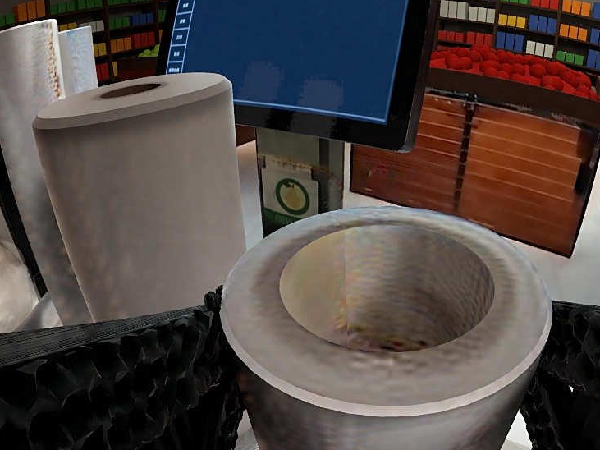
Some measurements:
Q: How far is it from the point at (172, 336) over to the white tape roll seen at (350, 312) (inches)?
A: 2.3 inches
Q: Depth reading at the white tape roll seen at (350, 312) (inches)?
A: 3.9 inches
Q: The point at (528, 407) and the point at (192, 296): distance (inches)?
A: 7.3 inches
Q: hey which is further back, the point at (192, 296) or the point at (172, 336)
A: the point at (192, 296)
